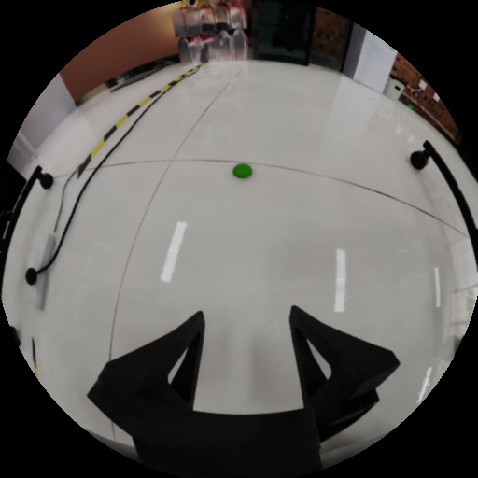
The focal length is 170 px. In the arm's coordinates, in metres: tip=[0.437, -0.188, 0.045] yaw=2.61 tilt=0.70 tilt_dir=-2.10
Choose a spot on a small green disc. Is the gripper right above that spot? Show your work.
Small green disc: at (242, 173)
Going straight down, the gripper lands at: (246, 311)
Offset right in the picture ~ -0.001 m
Offset up in the picture ~ 0.190 m
Picture right, in the arm's axes = (cos(yaw), sin(yaw)) = (cos(2.61), sin(2.61)) = (-0.862, 0.507)
Picture up, in the arm's axes = (-sin(yaw), cos(yaw)) = (-0.507, -0.862)
Move = offset right * picture right + offset up * picture up = -0.001 * (-0.862, 0.507) + 0.190 * (-0.507, -0.862) = (-0.095, -0.164) m
New position = tip + move = (0.437, -0.188) + (-0.095, -0.164) = (0.342, -0.352) m
Length of the move = sqrt((-0.095)**2 + (-0.164)**2) = 0.190 m
Lined up (within 0.02 m)? 0.190 >= 0.02, so no
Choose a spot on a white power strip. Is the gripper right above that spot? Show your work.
White power strip: at (48, 246)
Going straight down, the gripper lands at: (246, 311)
Offset right in the picture ~ -0.429 m
Offset up in the picture ~ 0.071 m
Picture right, in the arm's axes = (cos(yaw), sin(yaw)) = (cos(2.61), sin(2.61)) = (-0.862, 0.507)
Picture up, in the arm's axes = (-sin(yaw), cos(yaw)) = (-0.507, -0.862)
Move = offset right * picture right + offset up * picture up = -0.429 * (-0.862, 0.507) + 0.071 * (-0.507, -0.862) = (0.334, -0.279) m
New position = tip + move = (0.437, -0.188) + (0.334, -0.279) = (0.771, -0.467) m
Length of the move = sqrt(0.334**2 + (-0.279)**2) = 0.435 m
Lined up (within 0.02 m)? 0.435 >= 0.02, so no
